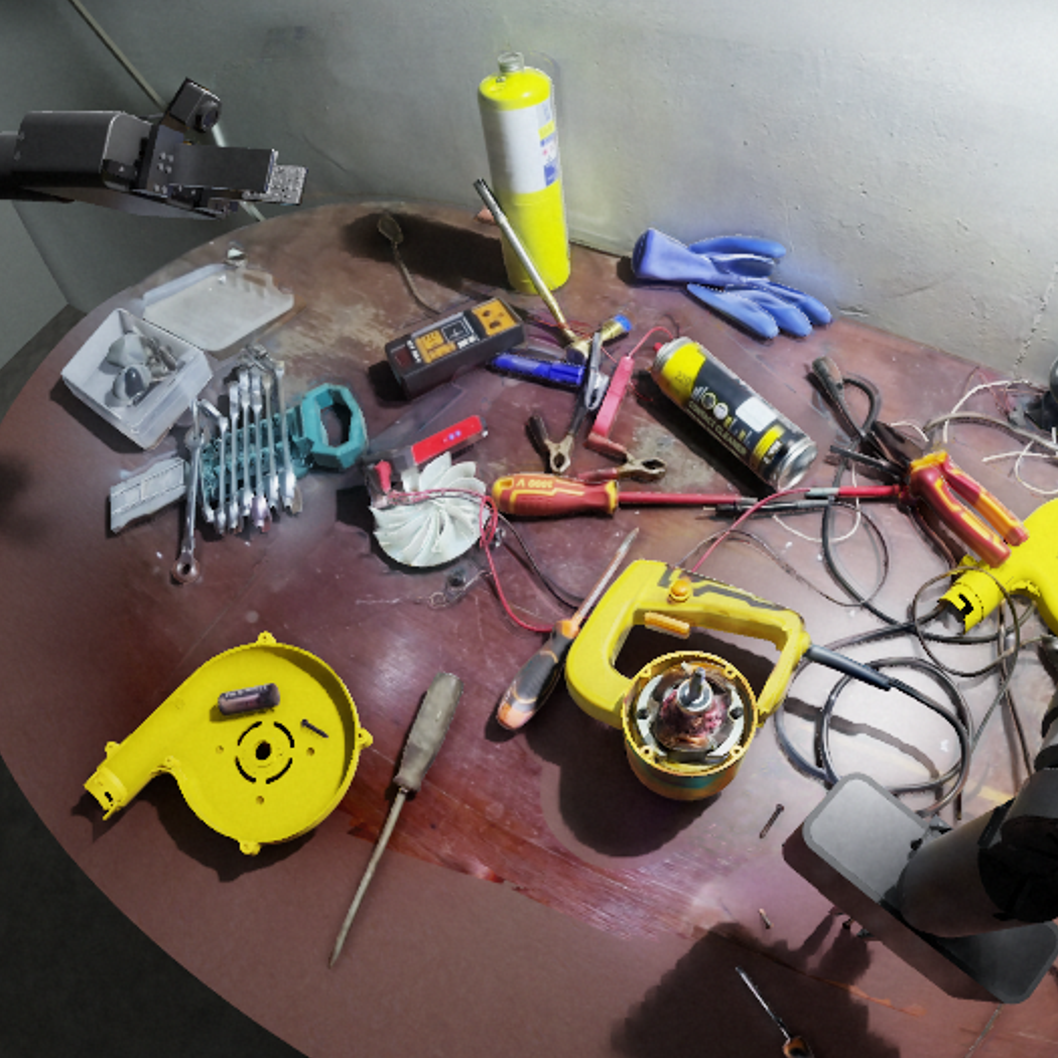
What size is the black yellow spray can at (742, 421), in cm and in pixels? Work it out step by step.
Physical span ≈ 18.3 cm
Edge pixels: (654, 346), (805, 474)
Apparent span = √((805 − 654)² + (474 − 346)²) = 198 px
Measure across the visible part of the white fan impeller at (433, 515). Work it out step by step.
Physical span ≈ 10.4 cm
Edge pixels: (382, 548), (486, 483)
Apparent span = √((486 − 382)² + (548 − 483)²) = 123 px
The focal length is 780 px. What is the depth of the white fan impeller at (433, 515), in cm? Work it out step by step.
Distance = focal length × physical span / apparent span = 780 × 10.4 / 123 = 66.0 cm
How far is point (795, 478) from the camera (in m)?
0.653
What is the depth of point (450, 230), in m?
0.927
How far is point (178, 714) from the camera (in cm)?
52.8
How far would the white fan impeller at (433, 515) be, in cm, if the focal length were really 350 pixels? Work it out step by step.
Distance = focal length × physical span / apparent span = 350 × 10.4 / 123 = 29.6 cm
